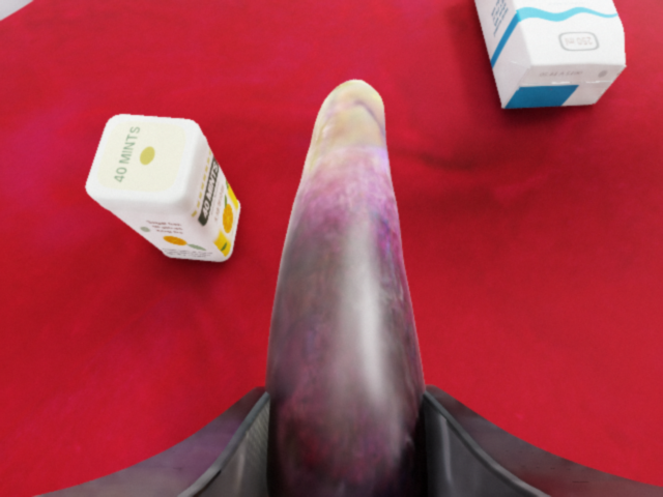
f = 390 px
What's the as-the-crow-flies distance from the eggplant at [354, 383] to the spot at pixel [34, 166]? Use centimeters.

Roughly 27.2 centimeters

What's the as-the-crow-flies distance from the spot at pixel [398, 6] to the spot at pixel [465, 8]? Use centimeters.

Roughly 5.2 centimeters

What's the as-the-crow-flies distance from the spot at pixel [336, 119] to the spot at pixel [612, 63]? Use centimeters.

Roughly 20.6 centimeters

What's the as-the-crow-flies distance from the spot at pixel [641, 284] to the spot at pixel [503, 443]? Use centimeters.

Roughly 21.6 centimeters

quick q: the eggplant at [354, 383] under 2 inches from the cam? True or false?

False

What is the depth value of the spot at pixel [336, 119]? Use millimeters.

Roughly 134 millimeters

